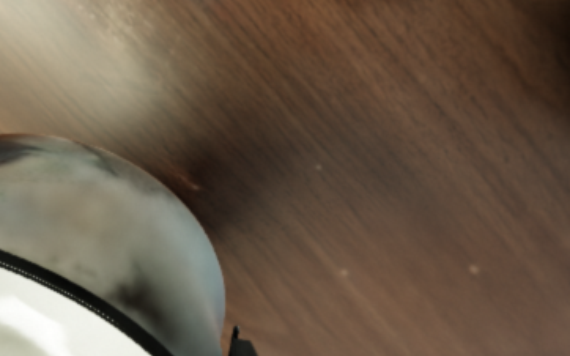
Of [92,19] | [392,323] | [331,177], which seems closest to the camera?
[92,19]

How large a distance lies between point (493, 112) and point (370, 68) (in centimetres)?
5.6

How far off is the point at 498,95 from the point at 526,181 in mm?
45

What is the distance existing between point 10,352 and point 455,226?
0.198 meters

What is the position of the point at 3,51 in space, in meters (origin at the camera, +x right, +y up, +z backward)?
(-0.120, 0.054, -0.122)

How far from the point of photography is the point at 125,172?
3.12 inches

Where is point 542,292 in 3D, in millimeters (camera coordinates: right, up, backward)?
(126, -56, -208)

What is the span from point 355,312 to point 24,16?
0.709ft

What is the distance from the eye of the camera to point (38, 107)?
134 mm

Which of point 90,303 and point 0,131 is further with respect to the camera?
point 0,131

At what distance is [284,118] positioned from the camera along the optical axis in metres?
0.150

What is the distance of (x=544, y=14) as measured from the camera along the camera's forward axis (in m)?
0.145

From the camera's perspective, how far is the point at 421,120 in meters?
0.158

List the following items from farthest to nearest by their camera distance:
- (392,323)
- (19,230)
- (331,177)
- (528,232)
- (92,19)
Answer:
1. (392,323)
2. (528,232)
3. (331,177)
4. (92,19)
5. (19,230)

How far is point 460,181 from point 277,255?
92 millimetres

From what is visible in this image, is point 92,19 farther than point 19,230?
Yes

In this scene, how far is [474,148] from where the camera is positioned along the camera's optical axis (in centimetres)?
16.7

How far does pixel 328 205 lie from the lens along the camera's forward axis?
172 millimetres

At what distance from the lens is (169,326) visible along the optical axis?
58 millimetres

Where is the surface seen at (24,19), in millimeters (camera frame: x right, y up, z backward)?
(-107, 65, -118)

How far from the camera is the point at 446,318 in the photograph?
212mm

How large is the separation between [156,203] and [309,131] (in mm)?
89

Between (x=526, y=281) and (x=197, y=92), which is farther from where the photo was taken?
(x=526, y=281)
